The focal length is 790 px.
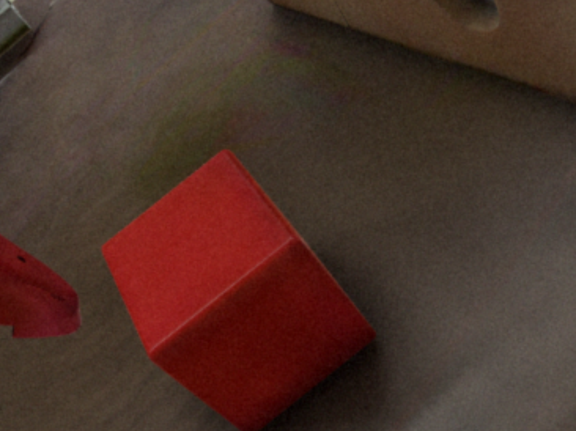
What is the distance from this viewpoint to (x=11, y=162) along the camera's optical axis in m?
0.294

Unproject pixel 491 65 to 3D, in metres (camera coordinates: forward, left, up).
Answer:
(0.194, -0.049, 0.036)

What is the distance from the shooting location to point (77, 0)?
351 mm

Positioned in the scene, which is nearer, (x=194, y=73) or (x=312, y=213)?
(x=312, y=213)

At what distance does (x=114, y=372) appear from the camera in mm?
203

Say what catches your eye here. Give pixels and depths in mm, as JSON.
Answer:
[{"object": "red cube", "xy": [265, 345], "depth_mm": 155}]

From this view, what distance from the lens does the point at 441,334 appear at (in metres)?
0.163

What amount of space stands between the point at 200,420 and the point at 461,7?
0.115 meters

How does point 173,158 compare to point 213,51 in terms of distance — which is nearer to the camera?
point 173,158

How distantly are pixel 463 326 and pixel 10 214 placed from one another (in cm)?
17.4

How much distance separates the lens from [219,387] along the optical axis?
0.156 meters

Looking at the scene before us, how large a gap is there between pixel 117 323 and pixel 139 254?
2.21 inches

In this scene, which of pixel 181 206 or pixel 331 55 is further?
pixel 331 55

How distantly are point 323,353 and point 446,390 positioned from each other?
1.04 inches

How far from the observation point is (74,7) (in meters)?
0.349

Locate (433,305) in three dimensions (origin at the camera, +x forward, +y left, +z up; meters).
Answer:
(0.168, -0.031, -0.019)

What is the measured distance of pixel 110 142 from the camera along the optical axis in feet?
0.883

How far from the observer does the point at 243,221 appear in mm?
154
